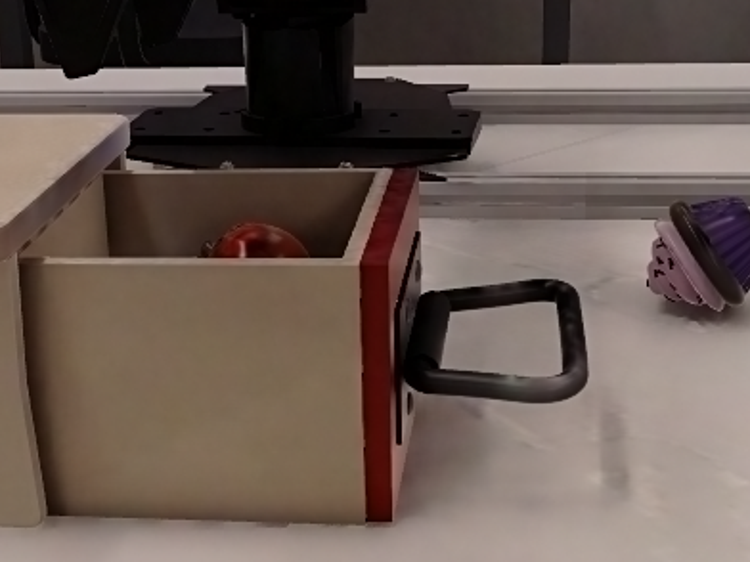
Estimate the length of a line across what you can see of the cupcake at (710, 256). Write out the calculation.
Actual size ≈ 4.6 cm
Opposite edges: (703, 303), (721, 199)
Size in the image = sqrt((721 - 703)^2 + (303 - 199)^2) = 106 px
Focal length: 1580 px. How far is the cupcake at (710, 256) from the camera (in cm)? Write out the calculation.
Distance = focal length * actual size / size in the image = 1580 * 4.6 / 106 = 68.6 cm
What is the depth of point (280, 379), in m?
0.493
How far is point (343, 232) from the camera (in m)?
0.586
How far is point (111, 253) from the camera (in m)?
0.600
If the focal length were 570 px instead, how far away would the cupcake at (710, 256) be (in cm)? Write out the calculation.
Distance = focal length * actual size / size in the image = 570 * 4.6 / 106 = 24.7 cm
